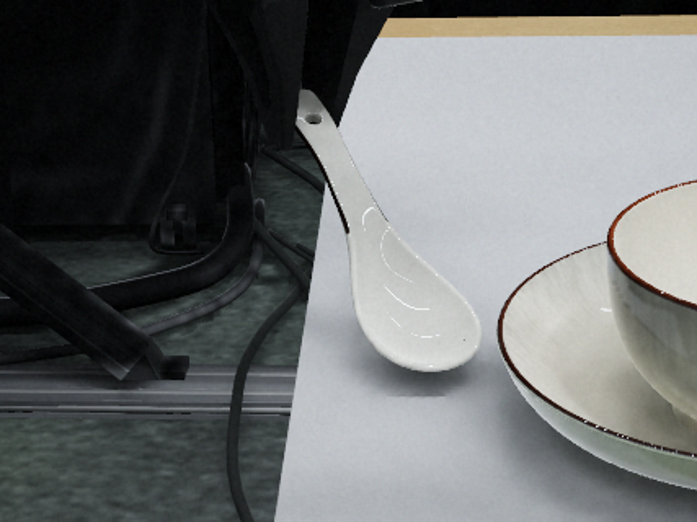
Q: Is the white ceramic spoon at (x=412, y=322) at a shallower depth than the spot at pixel (x=492, y=31)? Yes or no?
A: Yes.
Q: Which one is closer to the lens, the spot at pixel (x=666, y=18) or the spot at pixel (x=35, y=258), in this image?
A: The spot at pixel (x=666, y=18).
Q: The spot at pixel (x=322, y=185) or the spot at pixel (x=606, y=335), farther from camera?
A: The spot at pixel (x=322, y=185).
Q: camera to the spot at pixel (x=82, y=106) distance pls
In m, please.
A: 2.38 meters.
